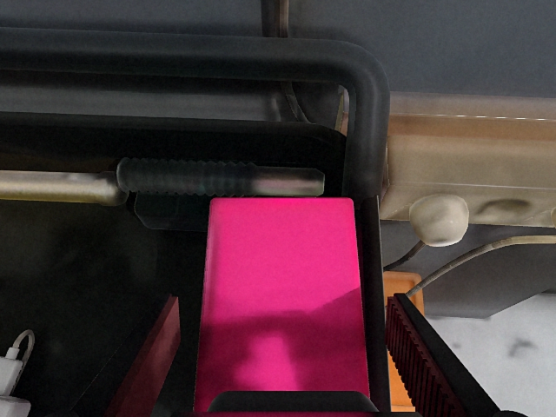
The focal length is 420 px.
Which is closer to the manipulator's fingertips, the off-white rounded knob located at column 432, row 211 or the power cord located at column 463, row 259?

the off-white rounded knob

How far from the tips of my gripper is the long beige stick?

149 millimetres

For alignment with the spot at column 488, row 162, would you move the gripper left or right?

right

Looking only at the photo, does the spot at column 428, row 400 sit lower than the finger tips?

yes

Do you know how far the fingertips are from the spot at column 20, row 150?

211 millimetres

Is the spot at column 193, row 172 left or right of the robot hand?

left

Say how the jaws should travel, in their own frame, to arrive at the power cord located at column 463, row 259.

151 millimetres right, 37 millimetres down, 150 millimetres forward

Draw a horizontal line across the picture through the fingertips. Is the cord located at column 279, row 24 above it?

yes

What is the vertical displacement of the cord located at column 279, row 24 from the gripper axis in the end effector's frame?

128 millimetres up

